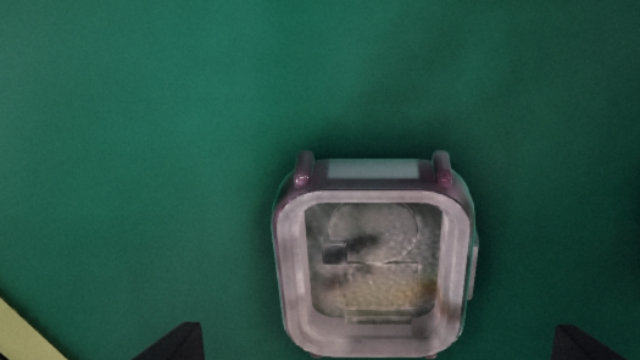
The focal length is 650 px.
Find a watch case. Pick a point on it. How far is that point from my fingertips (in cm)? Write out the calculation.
Where the fingertips would meet: at (377, 352), depth ≈ 11.1 cm
Watch case: at (341, 227), depth ≈ 11.9 cm
Forward = object depth - fingertip depth = 11.9 - 11.1 = 0.8 cm
Right of the fingertips ≈ -0.6 cm
Down from the fingertips ≈ -2.0 cm
Total distance = √(forward² + right² + down²) = √(0.8² + (-0.6)² + (-2.0)²) = 2.2 cm
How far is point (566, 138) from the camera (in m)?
0.11
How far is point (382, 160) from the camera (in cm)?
11.3
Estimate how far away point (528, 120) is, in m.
0.11
